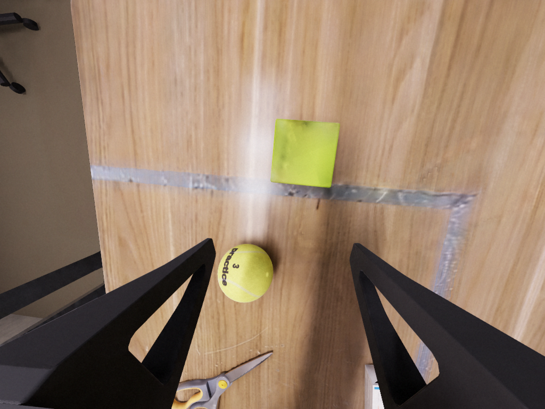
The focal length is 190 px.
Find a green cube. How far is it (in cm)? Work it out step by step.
Location: (301, 149)
Opposite edges: (302, 185), (308, 120)
Size in pixels = √((308 − 302)² + (185 − 120)²) = 65 px
True size ≈ 5.6 cm
Depth = focal length × true size ÷ size in pixels = 190 × 5.6 ÷ 65 = 16.4 cm
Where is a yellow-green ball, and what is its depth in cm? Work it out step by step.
Location: (252, 264)
Opposite edges: (217, 273), (273, 273)
Size in pixels = 273 − 217 = 56 px
True size ≈ 6.0 cm
Depth = focal length × true size ÷ size in pixels = 190 × 6.0 ÷ 56 = 20.4 cm
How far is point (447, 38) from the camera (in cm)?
18.6
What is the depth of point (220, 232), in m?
0.248
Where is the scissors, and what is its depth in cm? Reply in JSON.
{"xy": [210, 392], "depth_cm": 29.3}
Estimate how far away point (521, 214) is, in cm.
20.8
